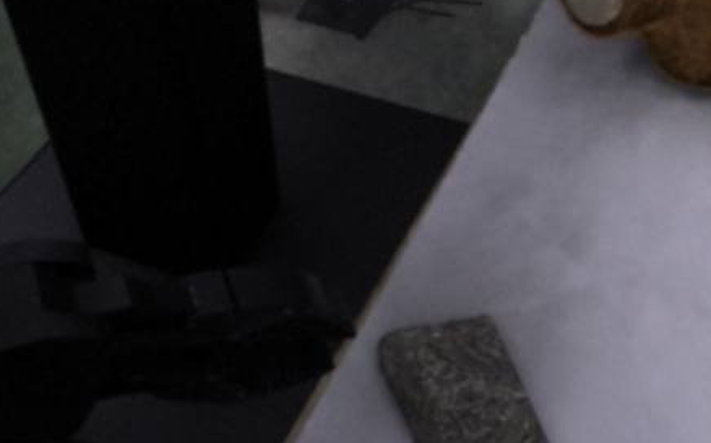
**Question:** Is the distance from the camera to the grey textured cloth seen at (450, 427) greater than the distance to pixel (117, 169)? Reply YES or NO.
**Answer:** NO

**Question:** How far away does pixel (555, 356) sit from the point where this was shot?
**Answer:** 0.644 m

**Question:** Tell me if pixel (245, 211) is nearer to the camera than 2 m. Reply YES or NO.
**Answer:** YES

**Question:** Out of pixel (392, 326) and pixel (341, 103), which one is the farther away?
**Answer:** pixel (341, 103)

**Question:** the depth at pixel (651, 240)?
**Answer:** 0.709 m

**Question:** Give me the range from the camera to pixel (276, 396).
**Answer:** 0.975 m

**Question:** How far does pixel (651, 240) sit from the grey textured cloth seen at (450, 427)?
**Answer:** 0.222 m

